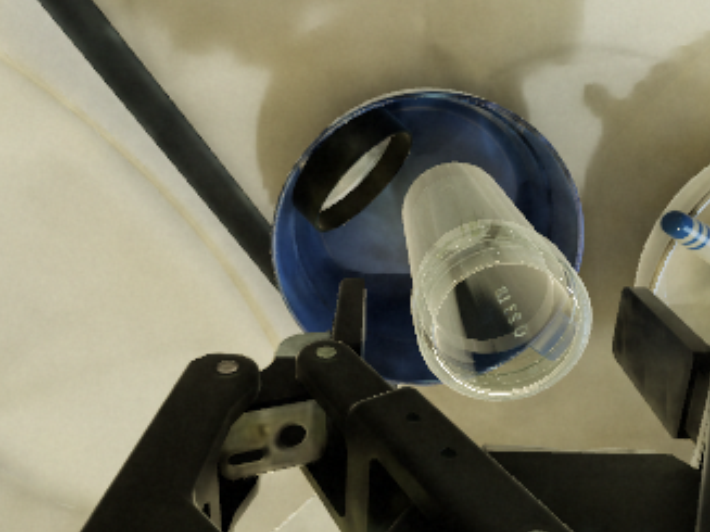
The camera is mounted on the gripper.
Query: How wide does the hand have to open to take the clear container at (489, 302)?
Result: 1.7 inches.
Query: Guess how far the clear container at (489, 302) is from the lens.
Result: 8.0 inches.
